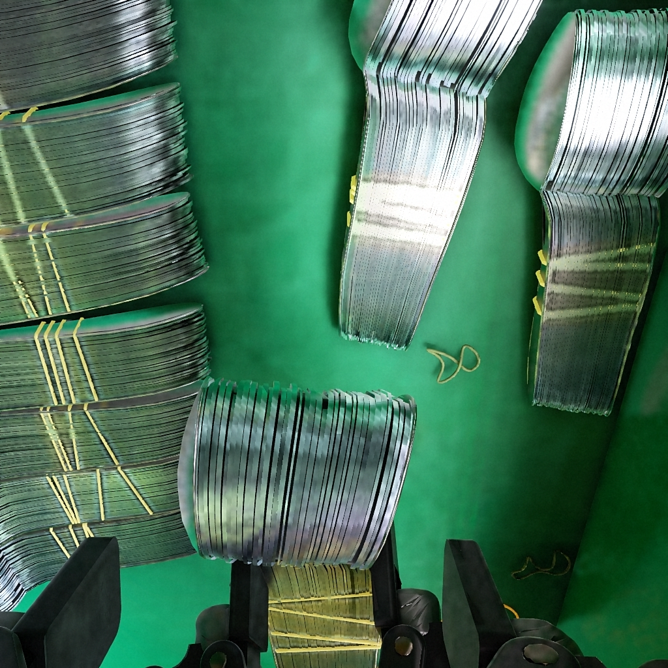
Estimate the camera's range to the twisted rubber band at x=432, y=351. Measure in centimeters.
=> Roughly 32.4 cm from the viewpoint.
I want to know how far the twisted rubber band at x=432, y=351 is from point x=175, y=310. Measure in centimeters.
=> It comes to 11.6 cm.
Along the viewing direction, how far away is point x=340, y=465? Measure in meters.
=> 0.173 m, roughly.
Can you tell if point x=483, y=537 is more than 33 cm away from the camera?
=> yes
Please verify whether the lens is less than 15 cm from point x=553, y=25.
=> no
